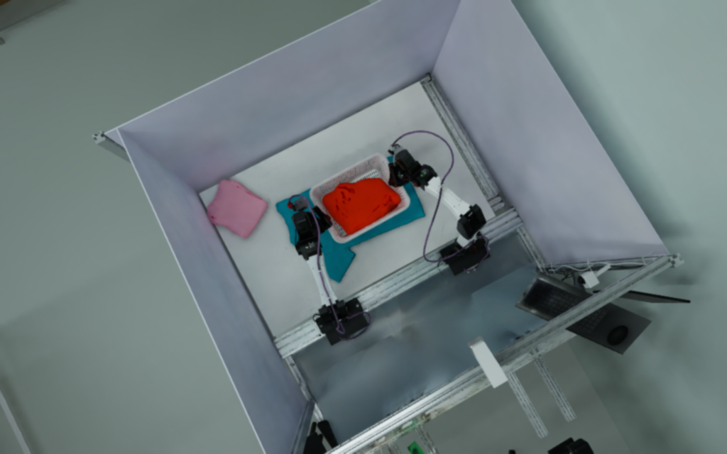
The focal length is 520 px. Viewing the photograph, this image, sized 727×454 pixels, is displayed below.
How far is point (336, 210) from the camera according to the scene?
6.861ft

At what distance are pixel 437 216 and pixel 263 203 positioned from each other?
76.1 cm

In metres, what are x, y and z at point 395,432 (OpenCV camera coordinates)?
(0.133, 0.864, 2.175)

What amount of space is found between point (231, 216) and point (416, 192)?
0.81m

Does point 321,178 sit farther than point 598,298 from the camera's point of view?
Yes

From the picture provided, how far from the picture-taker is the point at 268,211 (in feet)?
7.42

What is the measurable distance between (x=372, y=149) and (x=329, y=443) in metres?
1.26

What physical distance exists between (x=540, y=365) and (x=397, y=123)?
1.23 m

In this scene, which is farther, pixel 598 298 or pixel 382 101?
pixel 382 101

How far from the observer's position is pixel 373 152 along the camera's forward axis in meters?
2.31

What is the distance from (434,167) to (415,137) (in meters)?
0.16

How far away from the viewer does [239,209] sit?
7.273ft

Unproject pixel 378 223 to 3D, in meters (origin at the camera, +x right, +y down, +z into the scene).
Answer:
(0.058, -0.013, 2.051)

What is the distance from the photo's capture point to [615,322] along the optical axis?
6.310 ft

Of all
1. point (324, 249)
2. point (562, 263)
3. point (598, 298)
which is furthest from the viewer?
point (324, 249)

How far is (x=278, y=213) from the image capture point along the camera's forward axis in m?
2.26

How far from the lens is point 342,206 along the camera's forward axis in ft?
6.88

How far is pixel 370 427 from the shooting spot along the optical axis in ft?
4.31

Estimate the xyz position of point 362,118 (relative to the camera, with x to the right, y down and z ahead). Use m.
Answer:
(-0.005, -0.489, 2.322)

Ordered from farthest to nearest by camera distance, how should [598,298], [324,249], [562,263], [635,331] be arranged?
[324,249] > [562,263] > [635,331] > [598,298]

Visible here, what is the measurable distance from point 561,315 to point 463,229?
0.55 m

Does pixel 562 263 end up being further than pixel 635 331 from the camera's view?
Yes

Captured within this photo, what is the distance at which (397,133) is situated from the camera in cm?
232.1
